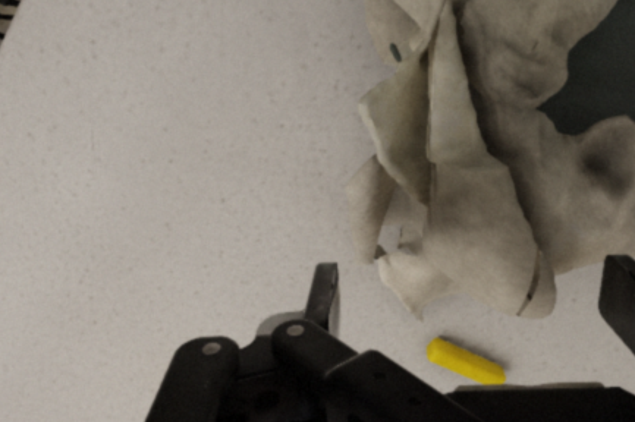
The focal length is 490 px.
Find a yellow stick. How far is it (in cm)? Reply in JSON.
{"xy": [448, 353], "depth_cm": 28.4}
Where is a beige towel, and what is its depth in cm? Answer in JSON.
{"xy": [462, 139], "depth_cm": 15.0}
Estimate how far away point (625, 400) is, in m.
0.09
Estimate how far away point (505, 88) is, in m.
0.15
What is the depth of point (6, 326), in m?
0.29
